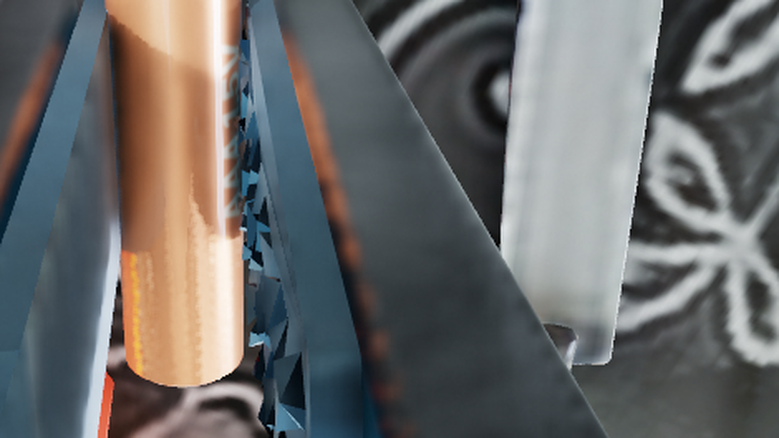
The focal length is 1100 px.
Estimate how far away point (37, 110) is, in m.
0.066
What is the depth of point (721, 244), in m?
0.133
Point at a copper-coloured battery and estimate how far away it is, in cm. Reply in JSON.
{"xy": [176, 264], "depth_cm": 8.7}
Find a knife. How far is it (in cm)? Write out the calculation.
Location: (579, 25)
Endpoints: (512, 47), (652, 69)
Size in the image = √((652 − 512)² + (69 − 47)²) = 142 px
True size ≈ 1.5 cm
Depth = focal length × true size / size in the image = 1100 × 1.5 / 142 = 11.6 cm
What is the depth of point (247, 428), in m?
0.143
